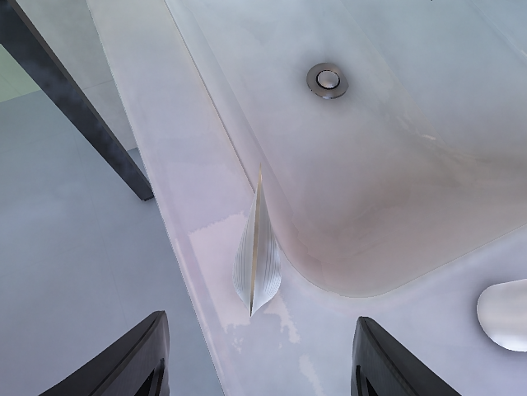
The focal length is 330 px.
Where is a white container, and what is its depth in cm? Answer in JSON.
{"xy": [254, 240], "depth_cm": 10.9}
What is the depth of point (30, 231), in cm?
96.9
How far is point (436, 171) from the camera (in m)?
0.391
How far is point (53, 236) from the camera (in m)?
0.964
